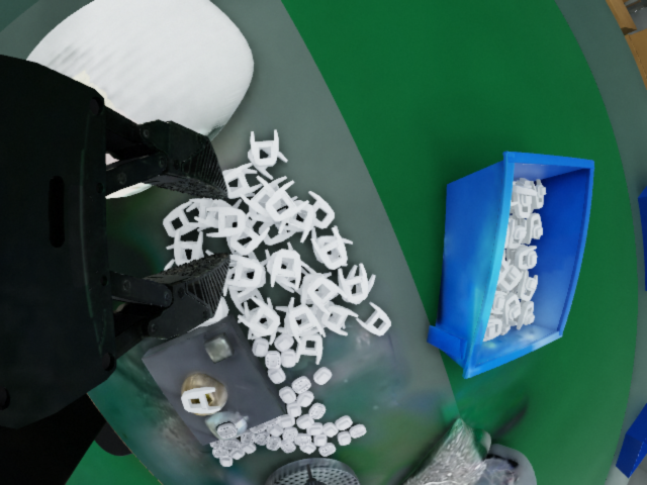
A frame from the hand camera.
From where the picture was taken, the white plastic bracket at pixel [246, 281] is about 226 mm away.
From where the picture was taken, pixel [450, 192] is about 278 mm away.
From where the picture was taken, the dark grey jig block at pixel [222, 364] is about 232 mm away.
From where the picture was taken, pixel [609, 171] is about 348 mm away.
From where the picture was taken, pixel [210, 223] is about 225 mm away.
